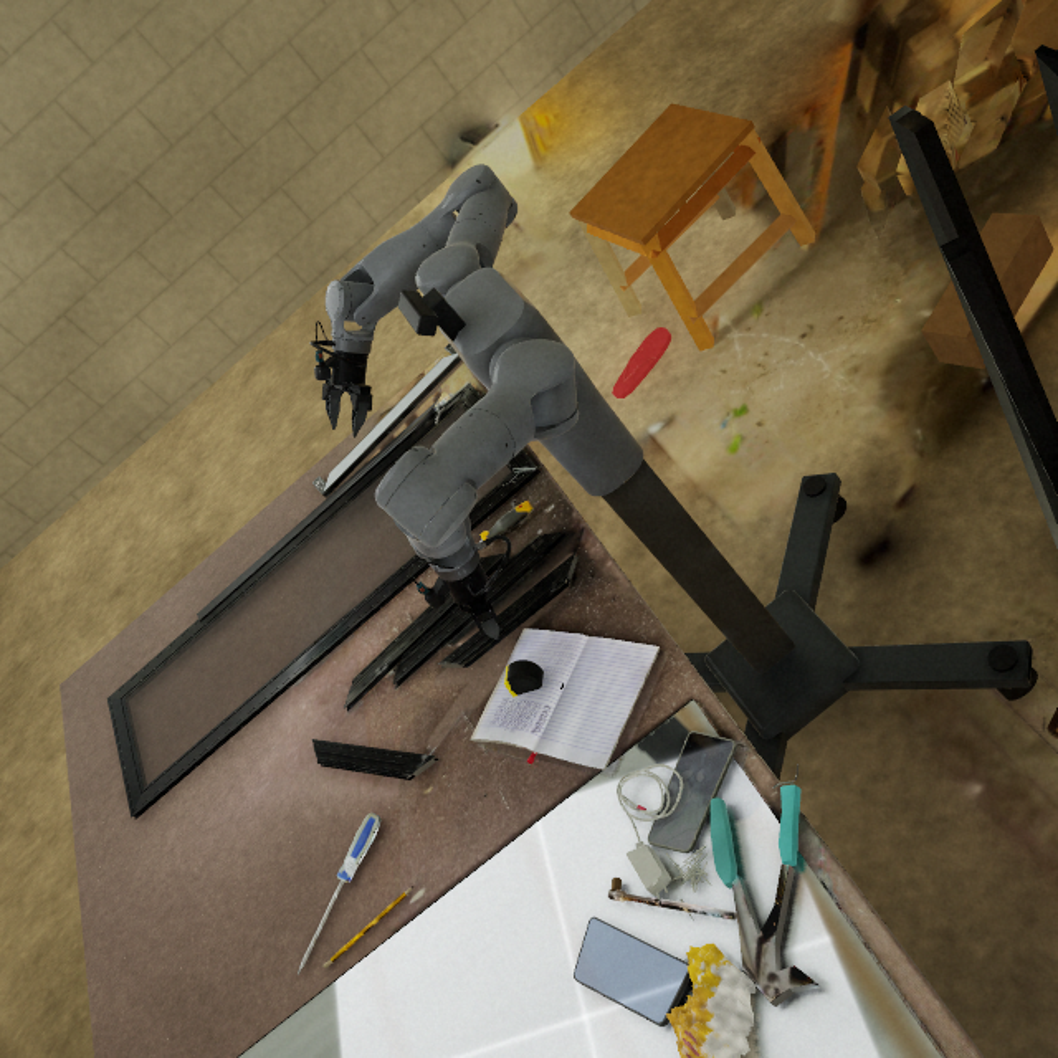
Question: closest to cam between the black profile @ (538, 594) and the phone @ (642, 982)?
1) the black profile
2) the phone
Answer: 2) the phone

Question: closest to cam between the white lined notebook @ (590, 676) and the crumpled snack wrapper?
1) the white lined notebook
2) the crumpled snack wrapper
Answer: 2) the crumpled snack wrapper

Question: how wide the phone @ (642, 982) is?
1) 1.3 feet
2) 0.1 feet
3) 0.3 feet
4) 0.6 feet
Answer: 3) 0.3 feet

